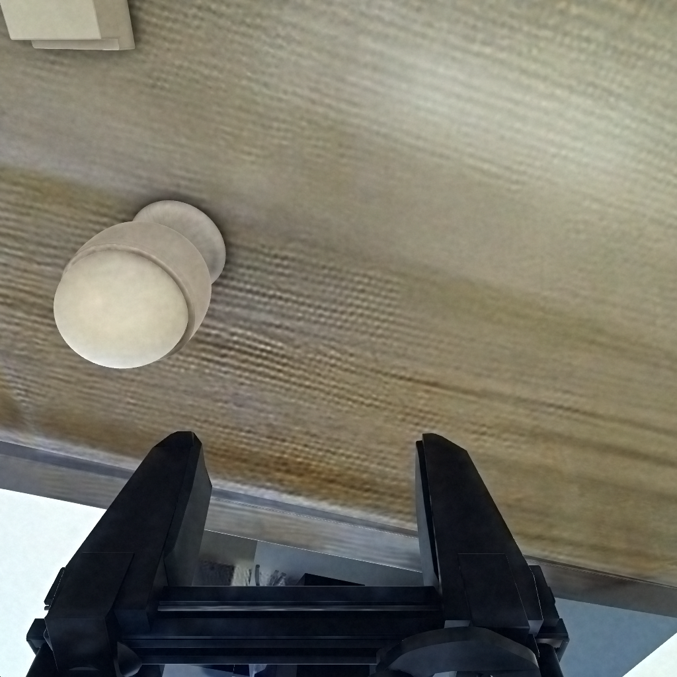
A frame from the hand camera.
The depth of the cup seen at column 175, row 223 is 21 centimeters.
The depth of the ball seen at column 147, row 313 is 16 centimeters.
The depth of point column 155, row 404 is 27 centimeters.
The depth of point column 469, row 238 is 21 centimeters.
The depth of point column 303, row 201 is 21 centimeters.
